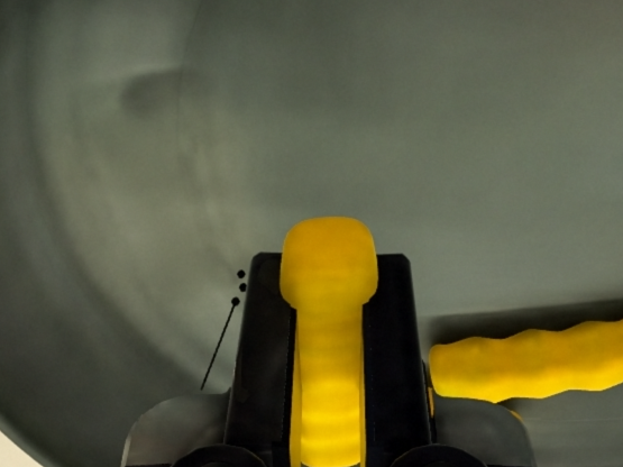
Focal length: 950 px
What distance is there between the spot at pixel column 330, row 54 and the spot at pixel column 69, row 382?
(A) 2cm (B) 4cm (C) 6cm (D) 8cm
D
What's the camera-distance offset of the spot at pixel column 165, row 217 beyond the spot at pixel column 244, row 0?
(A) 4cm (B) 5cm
A
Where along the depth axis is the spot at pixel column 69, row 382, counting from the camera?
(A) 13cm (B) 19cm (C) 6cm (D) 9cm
B
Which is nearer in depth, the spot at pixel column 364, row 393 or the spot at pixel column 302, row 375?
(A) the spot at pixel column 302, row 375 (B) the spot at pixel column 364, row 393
B
